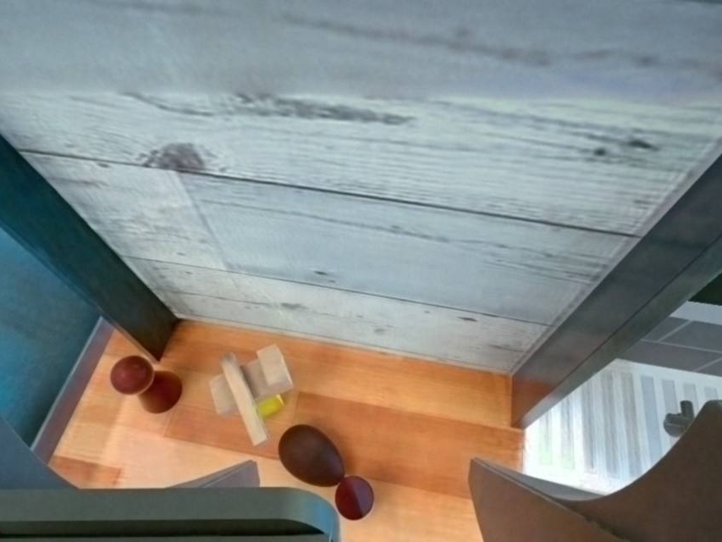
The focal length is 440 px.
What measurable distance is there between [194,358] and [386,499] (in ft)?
0.705

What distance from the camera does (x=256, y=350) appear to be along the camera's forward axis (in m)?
0.425

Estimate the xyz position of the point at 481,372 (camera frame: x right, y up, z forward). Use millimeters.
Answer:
(111, -94, 408)

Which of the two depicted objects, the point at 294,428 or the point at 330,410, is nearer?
the point at 294,428

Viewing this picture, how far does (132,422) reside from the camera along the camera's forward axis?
396mm

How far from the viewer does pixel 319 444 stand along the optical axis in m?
0.348

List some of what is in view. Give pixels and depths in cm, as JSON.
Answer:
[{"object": "dark red pointed cylinder", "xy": [354, 502], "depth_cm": 29.1}, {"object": "dark brown egg", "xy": [324, 467], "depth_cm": 34.1}, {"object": "small wooden block", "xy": [267, 384], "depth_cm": 31.8}, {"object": "long wooden stick", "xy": [237, 380], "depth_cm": 32.4}]

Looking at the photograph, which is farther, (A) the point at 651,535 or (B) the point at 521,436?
(B) the point at 521,436

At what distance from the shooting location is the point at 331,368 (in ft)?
1.358

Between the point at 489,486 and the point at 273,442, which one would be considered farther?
the point at 273,442

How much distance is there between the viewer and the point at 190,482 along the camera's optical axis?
0.367 feet

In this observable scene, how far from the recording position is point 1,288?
39.3cm

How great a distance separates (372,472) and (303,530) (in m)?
0.364

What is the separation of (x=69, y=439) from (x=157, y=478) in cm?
8.9

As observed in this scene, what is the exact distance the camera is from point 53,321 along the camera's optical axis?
17.67 inches

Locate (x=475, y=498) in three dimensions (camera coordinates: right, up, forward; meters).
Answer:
(0.037, -0.074, 0.144)

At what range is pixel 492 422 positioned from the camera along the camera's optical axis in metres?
0.387

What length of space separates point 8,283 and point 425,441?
1.288 feet
